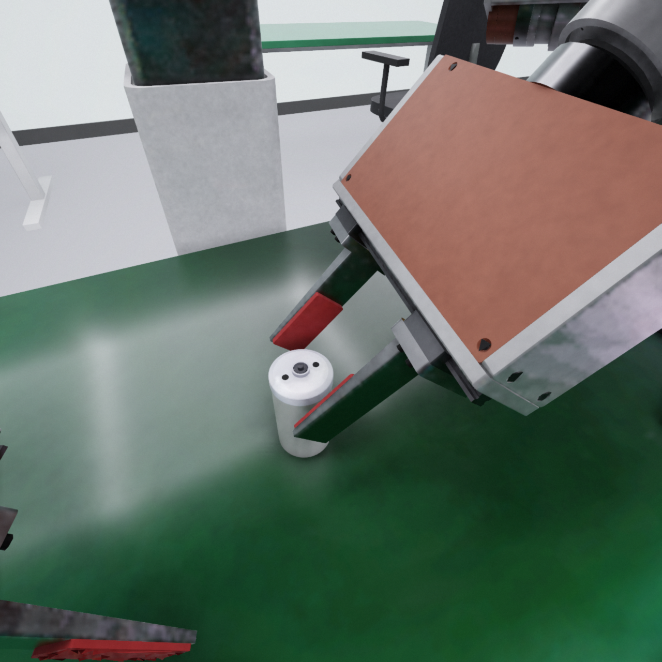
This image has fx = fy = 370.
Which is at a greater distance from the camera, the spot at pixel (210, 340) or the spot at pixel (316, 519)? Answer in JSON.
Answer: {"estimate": "spot at pixel (210, 340)"}
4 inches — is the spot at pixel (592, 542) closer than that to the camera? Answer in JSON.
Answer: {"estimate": false}
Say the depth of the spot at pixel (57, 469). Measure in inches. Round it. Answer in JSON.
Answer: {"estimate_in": 9}
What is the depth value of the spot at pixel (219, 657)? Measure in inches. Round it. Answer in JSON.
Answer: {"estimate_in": 7}
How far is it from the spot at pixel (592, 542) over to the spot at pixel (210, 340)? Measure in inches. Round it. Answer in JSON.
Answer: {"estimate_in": 11}
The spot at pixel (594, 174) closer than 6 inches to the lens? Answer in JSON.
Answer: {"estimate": true}
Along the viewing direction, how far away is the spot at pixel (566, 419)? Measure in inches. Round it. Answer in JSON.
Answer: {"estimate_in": 10}
